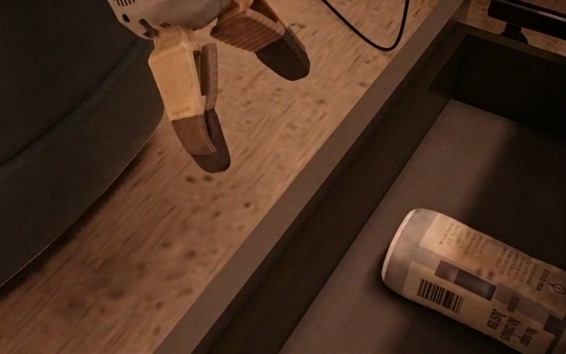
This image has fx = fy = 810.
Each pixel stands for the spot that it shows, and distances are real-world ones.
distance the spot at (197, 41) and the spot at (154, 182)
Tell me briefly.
My estimate is 11.6 inches.
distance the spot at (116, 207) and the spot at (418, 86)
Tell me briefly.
My estimate is 15.7 inches.
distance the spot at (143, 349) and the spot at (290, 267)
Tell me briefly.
My estimate is 11.9 inches.
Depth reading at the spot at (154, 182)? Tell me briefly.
It's 37.8 inches away.
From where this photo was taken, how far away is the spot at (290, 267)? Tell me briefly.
Somewhere near 21.6 inches.
